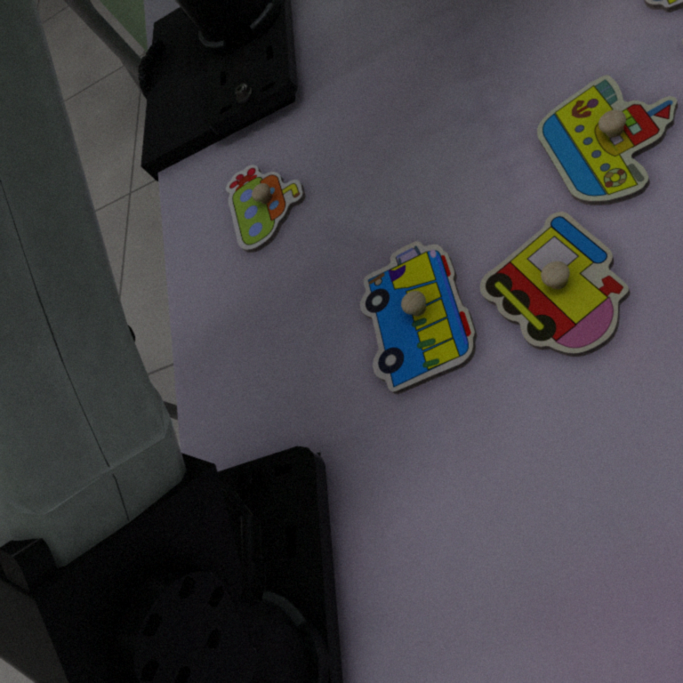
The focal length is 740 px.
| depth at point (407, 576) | 31.7 centimetres |
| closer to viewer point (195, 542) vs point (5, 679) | point (195, 542) |
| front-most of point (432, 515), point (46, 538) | point (46, 538) |
